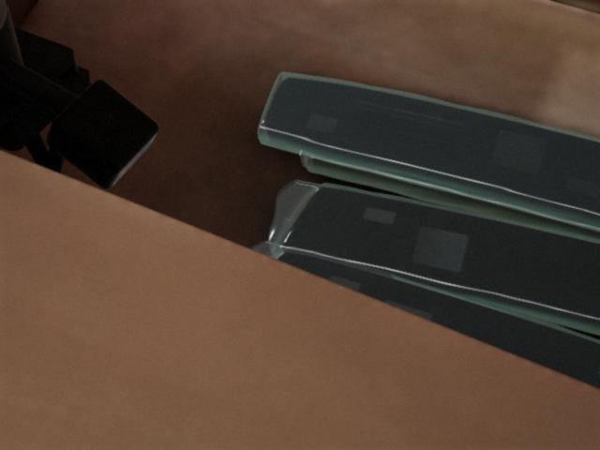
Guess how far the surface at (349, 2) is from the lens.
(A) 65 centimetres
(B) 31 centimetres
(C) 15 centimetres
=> A
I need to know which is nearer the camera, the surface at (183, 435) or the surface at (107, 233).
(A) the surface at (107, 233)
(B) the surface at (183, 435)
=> B
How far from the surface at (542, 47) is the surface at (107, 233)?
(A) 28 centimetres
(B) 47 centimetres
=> B
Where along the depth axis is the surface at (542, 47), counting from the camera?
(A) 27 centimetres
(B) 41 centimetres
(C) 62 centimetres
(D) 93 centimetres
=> C
